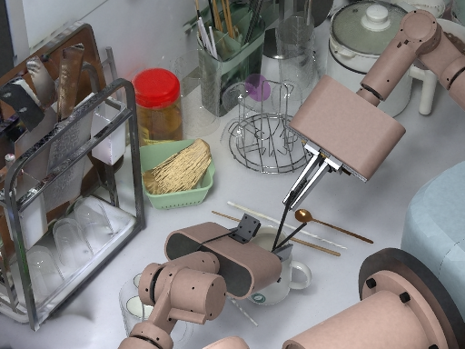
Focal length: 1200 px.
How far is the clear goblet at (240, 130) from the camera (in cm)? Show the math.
Real size ~ 9.8 cm
Opposite edges: (231, 150), (255, 102)
Apparent size = sqrt((255 - 231)**2 + (150 - 102)**2) = 54 px
Depth = focal length * real size / apparent size = 1200 * 9.8 / 54 = 217.8 cm
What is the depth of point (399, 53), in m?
1.786
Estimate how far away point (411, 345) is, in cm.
116.6
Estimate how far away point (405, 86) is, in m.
2.199
